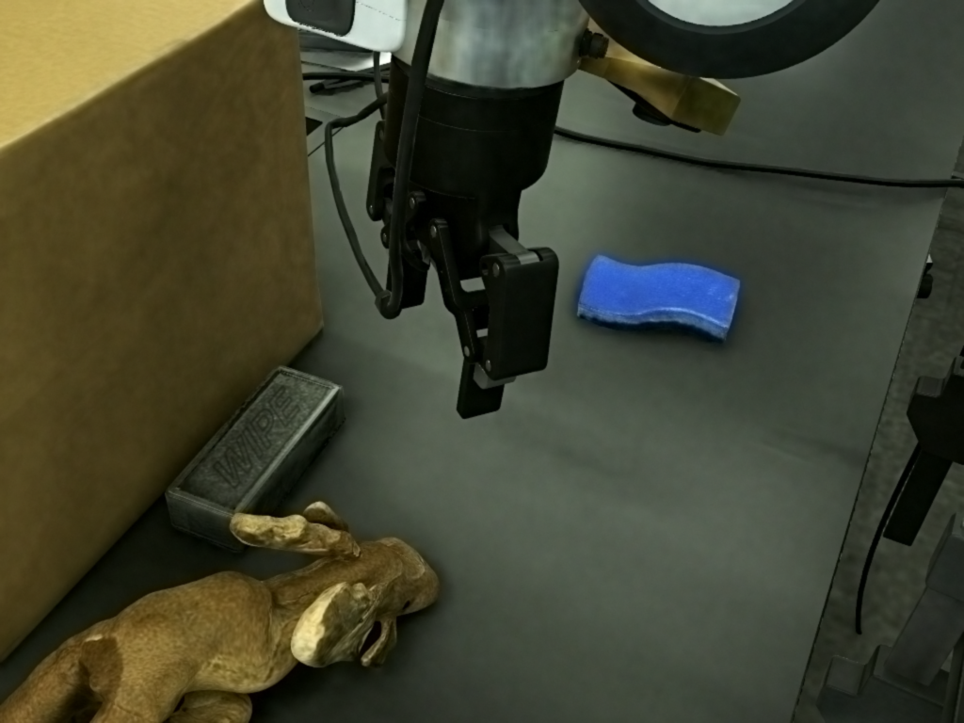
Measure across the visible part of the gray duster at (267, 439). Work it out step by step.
Physical span: about 12.9 cm
Edges: (193, 536), (316, 376)
Apparent span = sqrt((316 - 193)^2 + (536 - 376)^2) = 202 px
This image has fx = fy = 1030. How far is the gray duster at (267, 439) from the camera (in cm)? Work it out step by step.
Distance from the camera = focal length * physical span / apparent span = 1030 * 12.9 / 202 = 65.8 cm
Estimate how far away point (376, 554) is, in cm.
53.7
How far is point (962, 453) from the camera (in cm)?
62.5
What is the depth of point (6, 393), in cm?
47.1
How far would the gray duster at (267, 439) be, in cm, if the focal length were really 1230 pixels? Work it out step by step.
Distance from the camera = focal length * physical span / apparent span = 1230 * 12.9 / 202 = 78.5 cm
